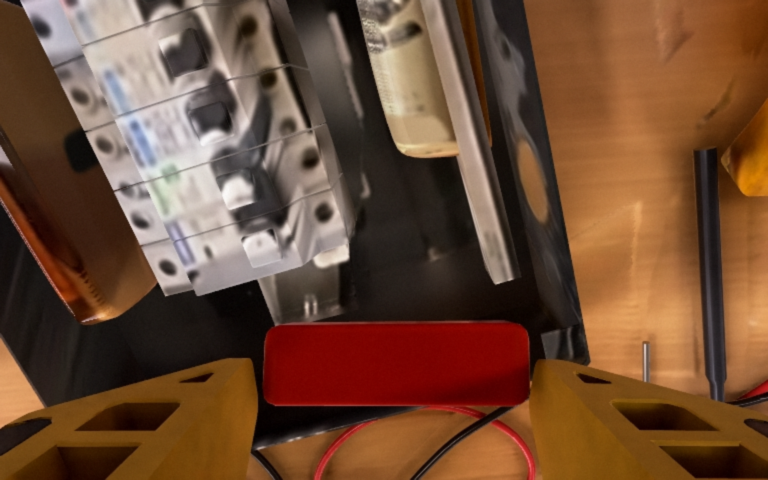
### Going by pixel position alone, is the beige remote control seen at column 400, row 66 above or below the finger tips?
In the photo, the beige remote control seen at column 400, row 66 is above the finger tips.

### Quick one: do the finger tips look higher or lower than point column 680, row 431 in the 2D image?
The finger tips are higher in the 2D image.

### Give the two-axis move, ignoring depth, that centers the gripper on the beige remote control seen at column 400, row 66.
Approximately 0.004 metres to the right and 0.049 metres up.

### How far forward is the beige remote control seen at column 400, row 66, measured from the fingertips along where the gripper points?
Looks like 0.117 metres.

